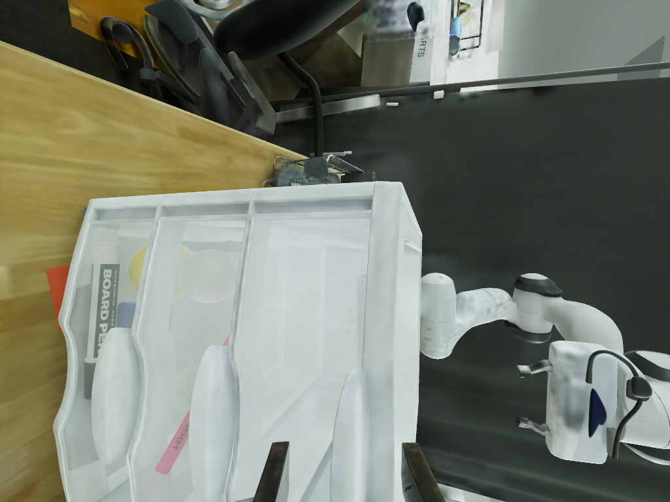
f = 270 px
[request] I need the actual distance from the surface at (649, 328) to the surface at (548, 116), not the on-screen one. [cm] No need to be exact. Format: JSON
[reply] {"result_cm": 78}
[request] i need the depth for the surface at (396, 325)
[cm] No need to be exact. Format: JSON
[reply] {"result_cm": 16}
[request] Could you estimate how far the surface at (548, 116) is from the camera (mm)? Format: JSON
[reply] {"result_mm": 899}
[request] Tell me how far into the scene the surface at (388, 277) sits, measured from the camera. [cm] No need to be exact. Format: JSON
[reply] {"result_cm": 13}
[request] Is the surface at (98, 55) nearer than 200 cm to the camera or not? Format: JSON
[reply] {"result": true}
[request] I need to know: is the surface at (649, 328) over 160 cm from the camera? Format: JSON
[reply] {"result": false}
